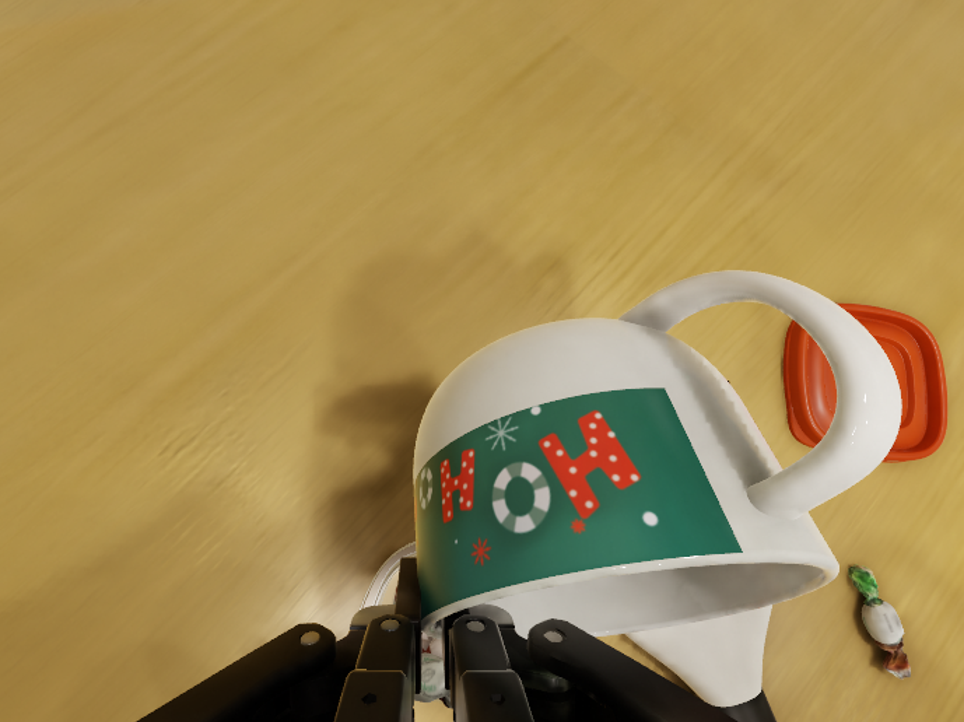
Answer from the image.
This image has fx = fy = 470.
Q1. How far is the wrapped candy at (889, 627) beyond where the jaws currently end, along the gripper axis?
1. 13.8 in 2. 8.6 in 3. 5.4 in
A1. 3.

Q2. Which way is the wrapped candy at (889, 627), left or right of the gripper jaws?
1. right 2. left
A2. 1.

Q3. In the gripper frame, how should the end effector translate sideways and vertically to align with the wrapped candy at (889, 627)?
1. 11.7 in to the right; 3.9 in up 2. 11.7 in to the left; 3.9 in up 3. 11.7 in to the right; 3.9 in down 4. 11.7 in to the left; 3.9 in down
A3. 3.

